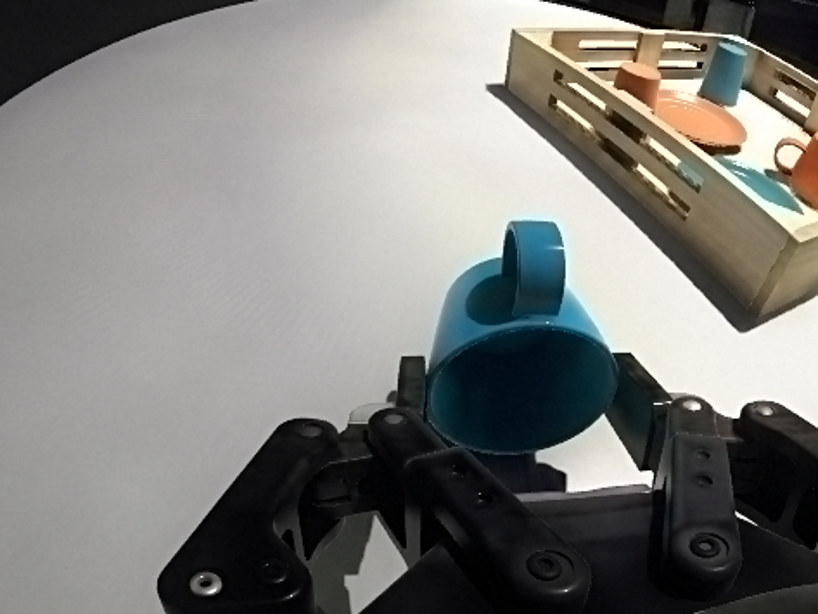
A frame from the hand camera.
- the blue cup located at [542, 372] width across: 5.0 centimetres
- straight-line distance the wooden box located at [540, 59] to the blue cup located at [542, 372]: 27.1 centimetres
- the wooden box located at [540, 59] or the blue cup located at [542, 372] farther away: The wooden box
